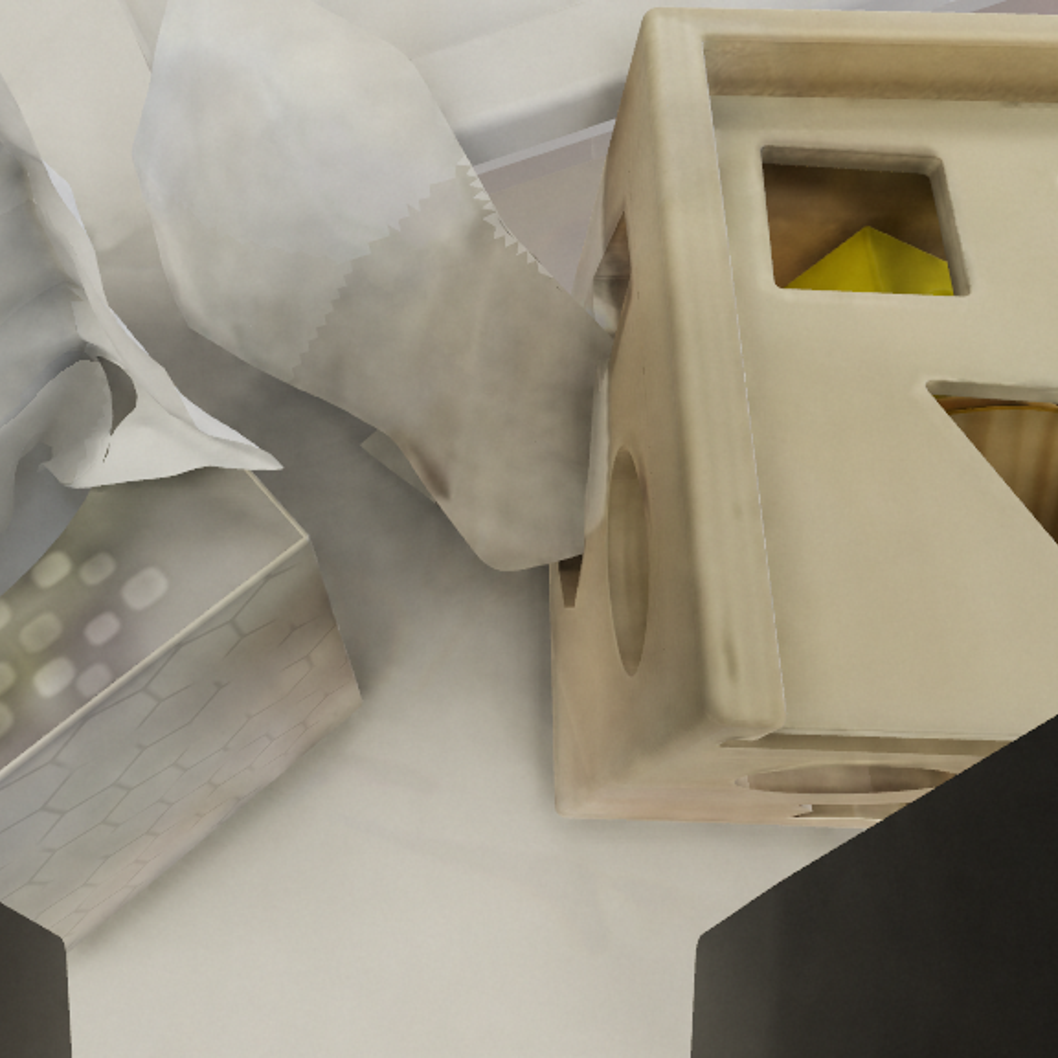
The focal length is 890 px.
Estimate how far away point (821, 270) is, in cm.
21.9
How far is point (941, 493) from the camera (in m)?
0.145
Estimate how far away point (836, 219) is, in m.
0.210
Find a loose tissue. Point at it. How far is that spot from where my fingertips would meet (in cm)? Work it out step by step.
Where the fingertips would meet: at (381, 997), depth ≈ 7.0 cm
Loose tissue: at (326, 169), depth ≈ 17.6 cm
Forward = object depth - fingertip depth = 17.6 - 7.0 = 10.6 cm
Right of the fingertips ≈ -1.4 cm
Down from the fingertips ≈ -10.8 cm
Straight-line distance = √(forward² + right² + down²) = √(10.6² + (-1.4)² + (-10.8)²) = 15.2 cm
